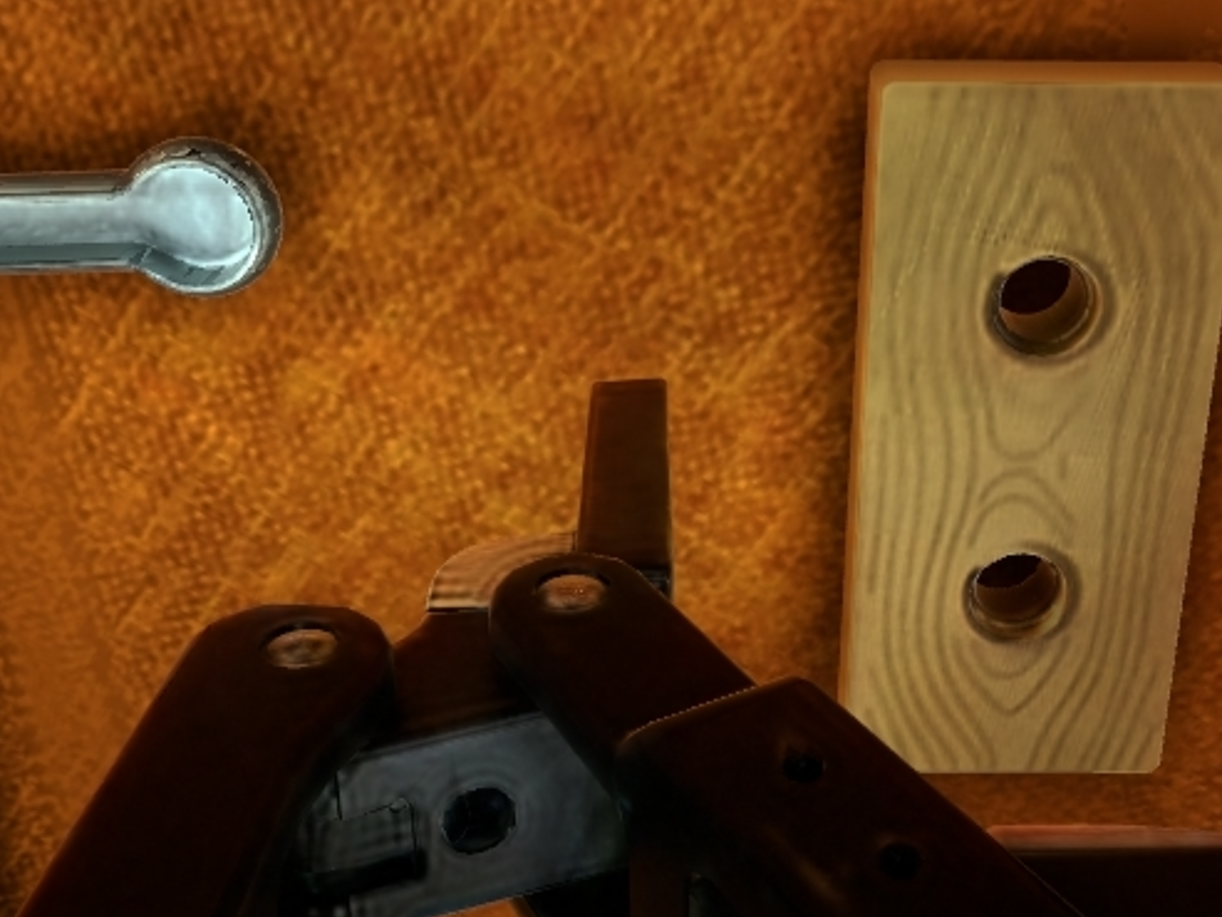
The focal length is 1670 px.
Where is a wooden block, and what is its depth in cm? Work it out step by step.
Location: (1126, 164)
Endpoints: (853, 405), (1206, 423)
Size in pixels = √((1206 - 853)² + (423 - 405)²) = 353 px
Actual size ≈ 4.0 cm
Distance from the camera = focal length · actual size / size in pixels = 1670 · 4.0 / 353 = 18.9 cm
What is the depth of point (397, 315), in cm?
19.4
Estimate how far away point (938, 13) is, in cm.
18.2
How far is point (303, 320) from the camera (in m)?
0.195
